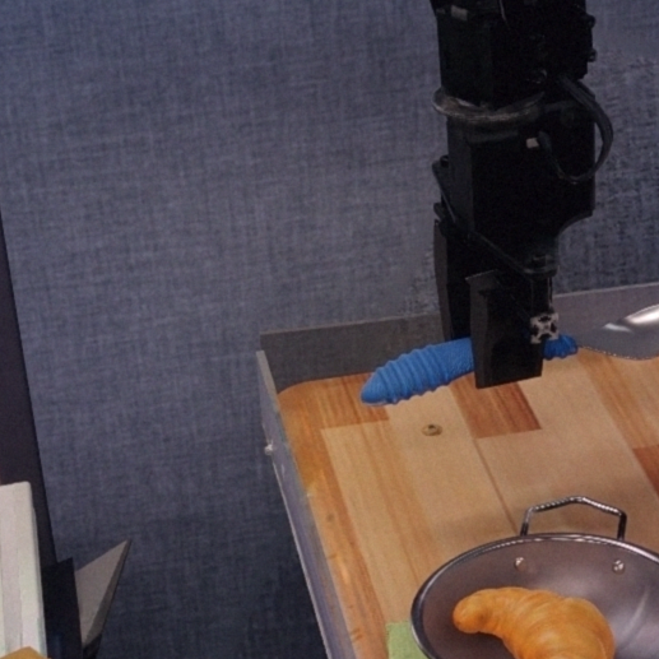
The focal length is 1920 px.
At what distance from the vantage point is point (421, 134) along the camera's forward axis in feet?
2.721

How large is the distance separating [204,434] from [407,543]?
0.172 metres

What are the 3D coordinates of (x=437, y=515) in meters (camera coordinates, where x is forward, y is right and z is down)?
(0.739, 0.042, 0.072)

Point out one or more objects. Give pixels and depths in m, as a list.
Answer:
- orange toy croissant (543, 625): 0.620 m
- silver metal bowl (618, 584): 0.658 m

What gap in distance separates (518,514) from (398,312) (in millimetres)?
154

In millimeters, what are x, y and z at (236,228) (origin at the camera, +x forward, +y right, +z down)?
(831, -40, -44)

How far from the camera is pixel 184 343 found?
0.848 meters

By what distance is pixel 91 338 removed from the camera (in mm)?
839

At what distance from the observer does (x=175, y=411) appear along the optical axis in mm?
861

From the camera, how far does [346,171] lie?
2.722 feet

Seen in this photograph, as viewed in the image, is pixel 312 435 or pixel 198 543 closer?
pixel 312 435

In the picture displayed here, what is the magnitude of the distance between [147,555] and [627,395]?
0.238m

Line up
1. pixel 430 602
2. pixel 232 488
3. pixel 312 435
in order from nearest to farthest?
pixel 430 602 < pixel 312 435 < pixel 232 488

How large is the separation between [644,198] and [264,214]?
173 millimetres

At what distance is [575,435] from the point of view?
783mm

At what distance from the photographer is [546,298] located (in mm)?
656

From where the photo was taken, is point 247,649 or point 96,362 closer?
point 96,362

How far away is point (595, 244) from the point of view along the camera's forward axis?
2.849 ft
